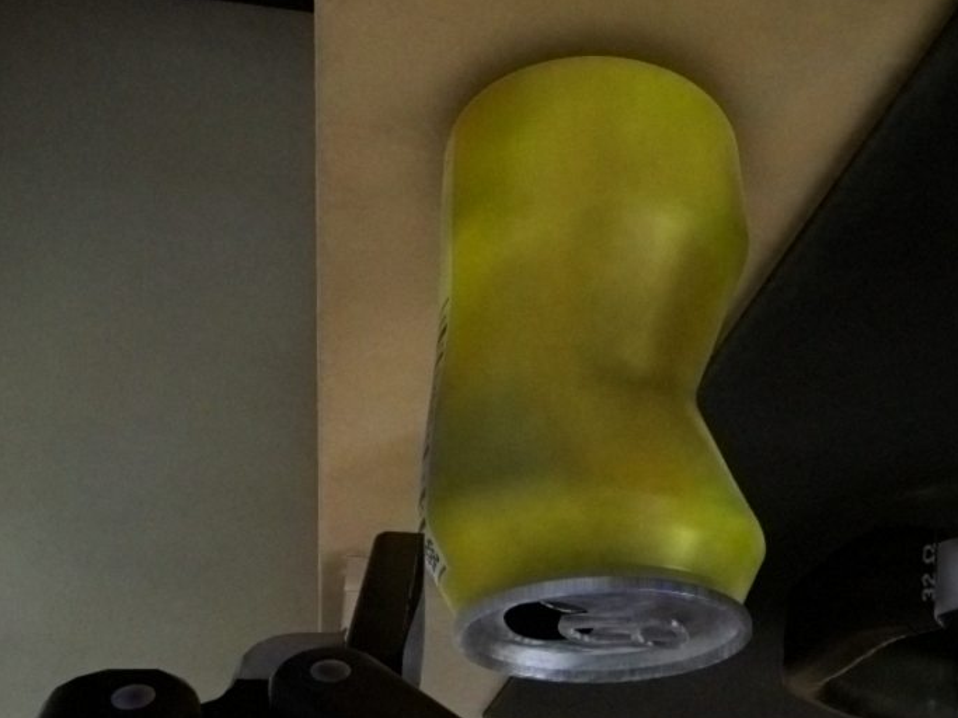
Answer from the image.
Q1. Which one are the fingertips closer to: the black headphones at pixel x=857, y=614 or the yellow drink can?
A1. the yellow drink can

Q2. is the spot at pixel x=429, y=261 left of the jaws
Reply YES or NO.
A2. YES

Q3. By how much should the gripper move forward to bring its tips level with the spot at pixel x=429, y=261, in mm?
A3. about 144 mm

